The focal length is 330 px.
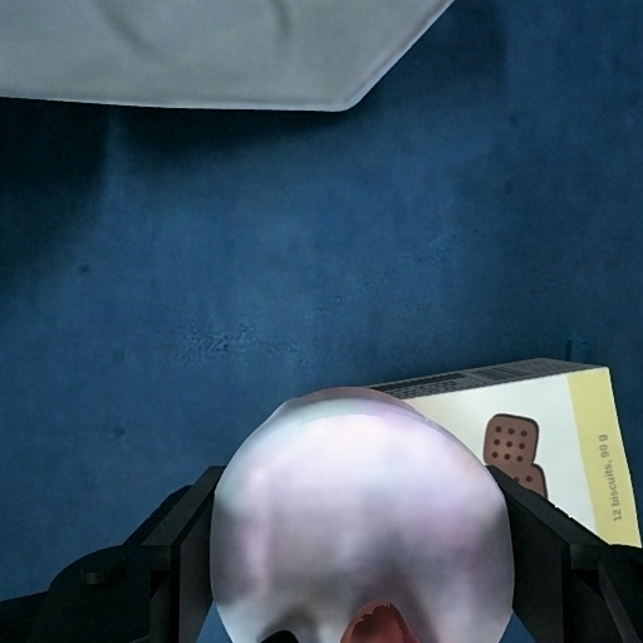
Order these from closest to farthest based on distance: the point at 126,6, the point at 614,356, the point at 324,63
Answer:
the point at 126,6, the point at 324,63, the point at 614,356

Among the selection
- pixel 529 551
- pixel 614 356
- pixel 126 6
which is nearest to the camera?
pixel 529 551

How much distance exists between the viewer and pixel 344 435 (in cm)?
6.7

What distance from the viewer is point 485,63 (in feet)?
0.671

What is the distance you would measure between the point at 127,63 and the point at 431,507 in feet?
0.546

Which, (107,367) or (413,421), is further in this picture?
(107,367)

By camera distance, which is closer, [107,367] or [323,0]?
[323,0]

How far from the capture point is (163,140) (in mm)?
206

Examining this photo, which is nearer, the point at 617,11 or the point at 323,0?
the point at 323,0

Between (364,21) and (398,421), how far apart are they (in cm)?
15.0

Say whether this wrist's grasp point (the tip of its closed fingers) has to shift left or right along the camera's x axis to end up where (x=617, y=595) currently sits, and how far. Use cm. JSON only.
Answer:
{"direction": "right", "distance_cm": 3.0}

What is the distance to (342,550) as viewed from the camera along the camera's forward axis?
66mm

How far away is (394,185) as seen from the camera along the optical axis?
0.204m

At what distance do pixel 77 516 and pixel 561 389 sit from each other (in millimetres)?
278

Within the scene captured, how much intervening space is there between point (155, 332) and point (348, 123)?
0.576 feet

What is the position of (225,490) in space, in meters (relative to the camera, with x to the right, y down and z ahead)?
(-0.020, 0.035, 0.069)

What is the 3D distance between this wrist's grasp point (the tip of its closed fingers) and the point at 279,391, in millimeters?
118

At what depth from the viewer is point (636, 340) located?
0.200 meters

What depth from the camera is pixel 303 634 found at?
0.066 metres

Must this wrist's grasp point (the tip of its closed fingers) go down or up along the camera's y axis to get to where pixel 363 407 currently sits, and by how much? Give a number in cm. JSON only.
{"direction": "up", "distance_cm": 3.1}

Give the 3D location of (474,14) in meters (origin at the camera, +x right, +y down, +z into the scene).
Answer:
(0.095, -0.190, 0.205)

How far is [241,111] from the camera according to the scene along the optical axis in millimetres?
206

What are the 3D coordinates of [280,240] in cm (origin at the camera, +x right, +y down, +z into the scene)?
(-2.5, -5.0, 20.4)

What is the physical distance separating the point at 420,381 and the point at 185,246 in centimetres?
16.3

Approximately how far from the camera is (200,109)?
0.206 metres

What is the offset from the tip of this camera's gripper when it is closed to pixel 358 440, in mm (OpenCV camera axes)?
(-1, -25, -22)

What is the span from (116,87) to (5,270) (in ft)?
0.501
